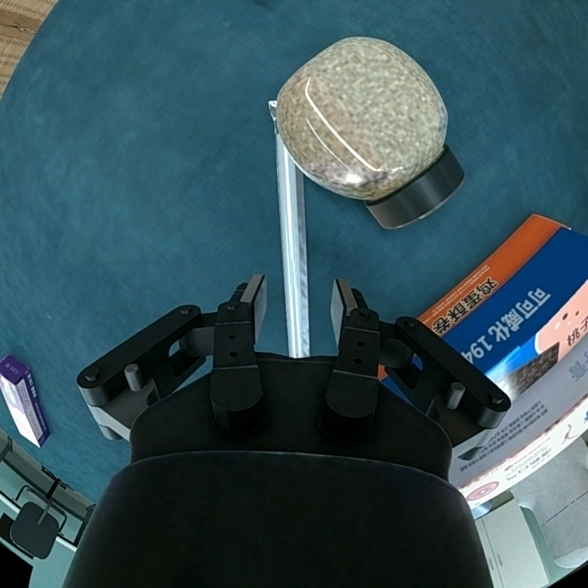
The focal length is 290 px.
In camera coordinates, the clear plastic wrapped straw at pixel [298, 278] has a depth of eight inches.
Given point [511, 239] and the purple toothpaste box at pixel [15, 379], the farther one from the lens is the purple toothpaste box at pixel [15, 379].
Along the camera's viewing axis, point [519, 494] is eleven inches out.
Of point [318, 77] and point [454, 483], the more remote from the camera is point [454, 483].
Seen from the camera, point [344, 68] lies at a depth of four inches.
In this image, the depth of point [314, 113] is roughly five inches.
